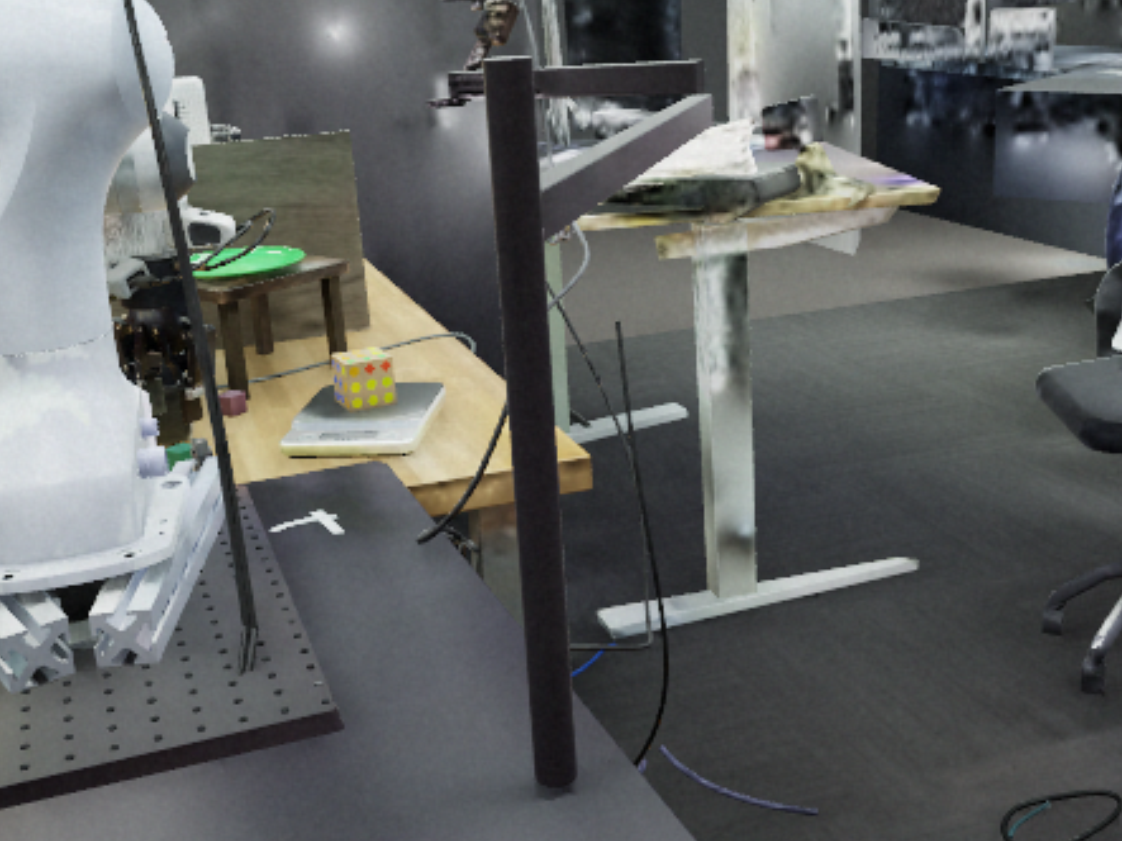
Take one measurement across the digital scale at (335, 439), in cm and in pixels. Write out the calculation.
Actual size ≈ 15.9 cm
Opposite edges: (291, 423), (435, 418)
Size in pixels = √((435 - 291)² + (423 - 418)²) = 144 px
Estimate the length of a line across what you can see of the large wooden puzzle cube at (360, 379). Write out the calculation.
Actual size ≈ 7.0 cm
Opposite edges: (334, 384), (394, 374)
Size in pixels = √((394 - 334)² + (384 - 374)²) = 61 px
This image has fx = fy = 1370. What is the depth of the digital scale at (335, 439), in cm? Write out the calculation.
Depth = focal length · actual size / size in pixels = 1370 · 15.9 / 144 = 151.3 cm
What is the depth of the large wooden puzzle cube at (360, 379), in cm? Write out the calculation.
Depth = focal length · actual size / size in pixels = 1370 · 7.0 / 61 = 157.2 cm
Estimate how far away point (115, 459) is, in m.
0.958
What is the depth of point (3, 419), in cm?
96.1
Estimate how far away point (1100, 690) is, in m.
2.277
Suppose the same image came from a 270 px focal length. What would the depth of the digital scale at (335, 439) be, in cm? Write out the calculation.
Depth = focal length · actual size / size in pixels = 270 · 15.9 / 144 = 29.8 cm
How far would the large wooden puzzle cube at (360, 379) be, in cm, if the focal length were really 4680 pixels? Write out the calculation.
Depth = focal length · actual size / size in pixels = 4680 · 7.0 / 61 = 537.0 cm
